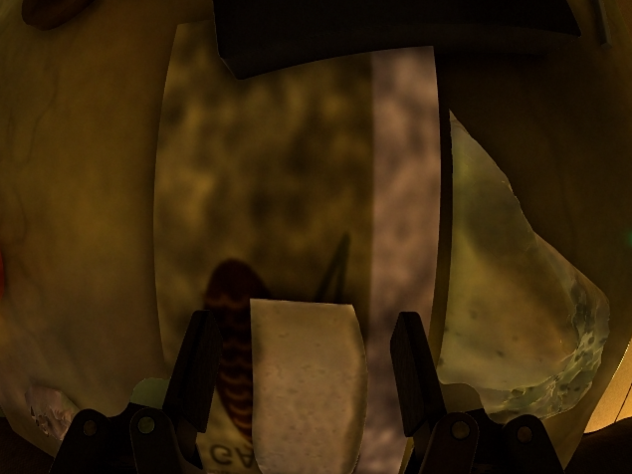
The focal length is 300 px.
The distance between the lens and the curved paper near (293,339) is 0.104 metres.
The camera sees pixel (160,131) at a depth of 0.096 metres.
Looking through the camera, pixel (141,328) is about 0.118 metres away.
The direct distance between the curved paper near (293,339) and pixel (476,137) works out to 0.108 metres.
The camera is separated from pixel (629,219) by 0.110 metres.
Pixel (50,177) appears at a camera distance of 0.108 metres.
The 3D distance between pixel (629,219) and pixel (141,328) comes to 0.283 metres.
